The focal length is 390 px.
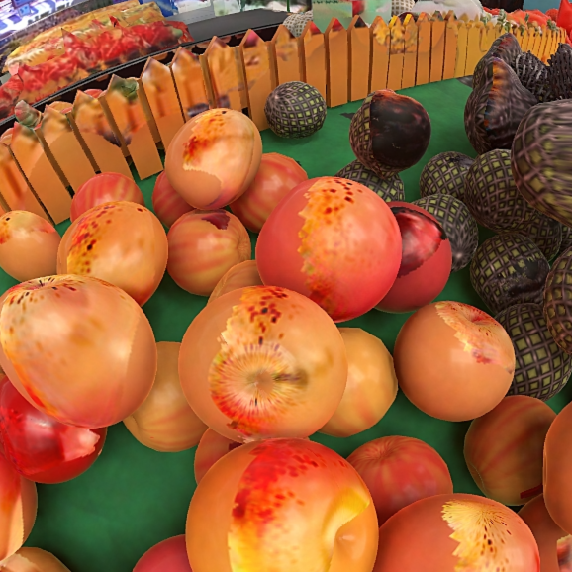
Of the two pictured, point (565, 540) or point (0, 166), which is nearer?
point (565, 540)

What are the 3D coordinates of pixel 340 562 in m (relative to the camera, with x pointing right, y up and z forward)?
(0.020, -0.096, 0.112)

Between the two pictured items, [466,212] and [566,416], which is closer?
[566,416]

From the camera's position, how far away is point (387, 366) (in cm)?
22.7

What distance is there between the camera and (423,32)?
1.680 ft

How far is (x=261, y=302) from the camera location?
0.16 meters

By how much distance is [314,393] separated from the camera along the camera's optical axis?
14.8cm

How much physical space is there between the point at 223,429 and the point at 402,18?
736 mm

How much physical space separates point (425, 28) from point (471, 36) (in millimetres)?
148

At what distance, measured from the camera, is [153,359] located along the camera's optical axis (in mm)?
184

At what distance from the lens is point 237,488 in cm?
12.1

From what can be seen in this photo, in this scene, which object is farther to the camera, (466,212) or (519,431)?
(466,212)

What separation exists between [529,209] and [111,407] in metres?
0.31

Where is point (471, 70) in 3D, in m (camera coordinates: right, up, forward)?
(0.362, 0.428, 0.633)

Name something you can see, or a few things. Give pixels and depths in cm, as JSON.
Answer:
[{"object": "pale orange fruit", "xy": [207, 166], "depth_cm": 26.6}]

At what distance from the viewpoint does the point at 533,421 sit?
19.0 cm

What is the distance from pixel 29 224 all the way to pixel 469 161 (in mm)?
406

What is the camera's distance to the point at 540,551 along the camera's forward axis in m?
0.14
